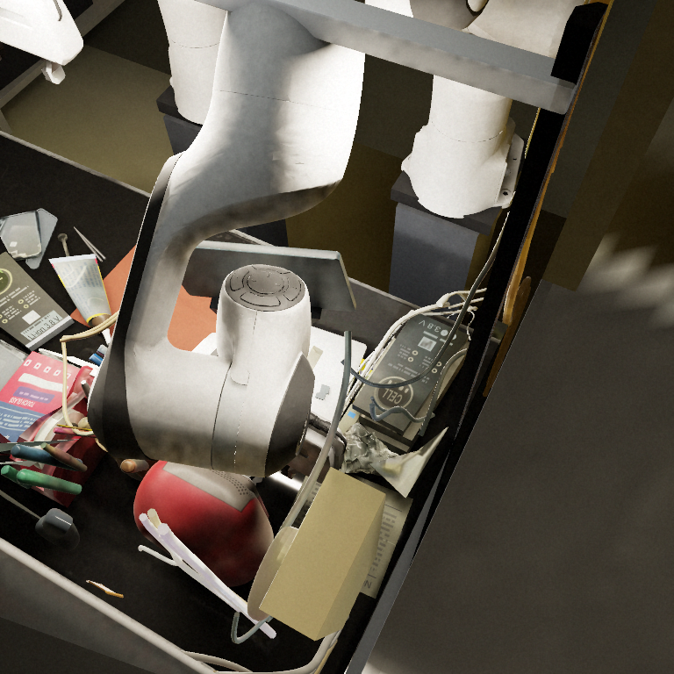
Could you tell me how far apart the silver glue tube at pixel (92, 296) and the grey phone at pixel (25, 233) really are? (in m)
0.194 m
Tell me the distance from the viewpoint to the point at (224, 53). (in m)
0.476 m
What's the straight distance from the point at (592, 17) over to the point at (76, 44)? (in m)
0.579 m
How far apart, point to point, are the point at (514, 50) and the point at (224, 53)? (in m)
0.199 m
Quick one: the point at (514, 50) or the silver glue tube at pixel (92, 296), which is farther out from the camera?
the silver glue tube at pixel (92, 296)
